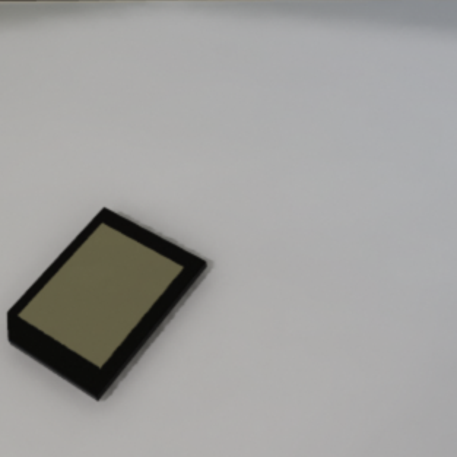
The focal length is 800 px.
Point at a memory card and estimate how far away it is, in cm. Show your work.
Location: (116, 257)
Edge pixels: (45, 366), (153, 232)
Apparent size = sqrt((153 - 45)^2 + (366 - 232)^2) = 172 px
True size ≈ 3.2 cm
Depth = focal length * true size / apparent size = 800 * 3.2 / 172 = 14.9 cm
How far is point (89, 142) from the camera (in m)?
0.166
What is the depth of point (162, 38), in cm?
18.1
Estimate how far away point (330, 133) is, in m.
0.161
